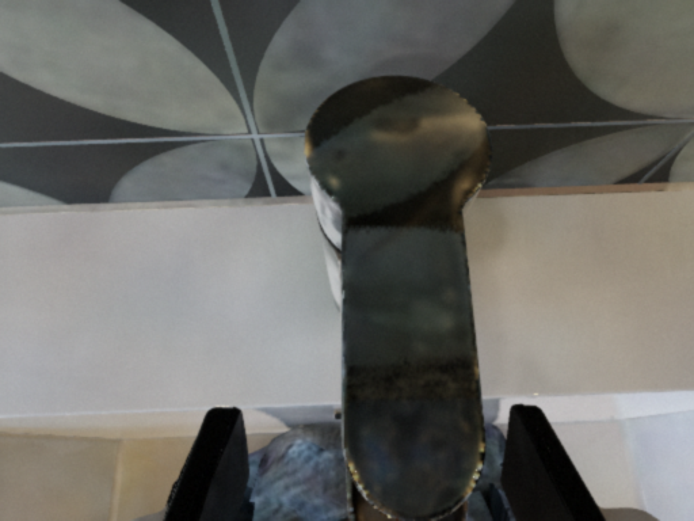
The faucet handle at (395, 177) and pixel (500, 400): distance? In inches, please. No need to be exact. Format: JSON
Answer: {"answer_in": 7}
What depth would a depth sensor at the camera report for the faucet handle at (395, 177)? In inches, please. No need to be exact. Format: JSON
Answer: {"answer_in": 5}
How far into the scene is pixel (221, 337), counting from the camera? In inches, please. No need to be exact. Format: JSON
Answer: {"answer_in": 11}
